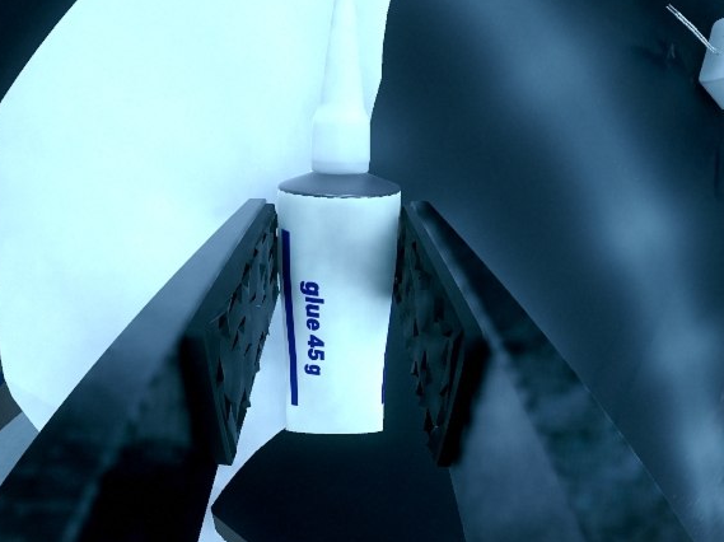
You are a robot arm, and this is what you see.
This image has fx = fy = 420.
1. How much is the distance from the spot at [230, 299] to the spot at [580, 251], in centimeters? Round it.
12 centimeters.
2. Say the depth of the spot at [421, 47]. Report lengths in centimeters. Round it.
12 centimeters.
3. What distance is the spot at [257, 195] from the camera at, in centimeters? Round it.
12 centimeters.
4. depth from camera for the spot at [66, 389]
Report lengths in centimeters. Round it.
13 centimeters.
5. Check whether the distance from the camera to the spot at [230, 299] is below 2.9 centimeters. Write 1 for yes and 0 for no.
0
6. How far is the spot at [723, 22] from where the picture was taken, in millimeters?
108 millimeters.
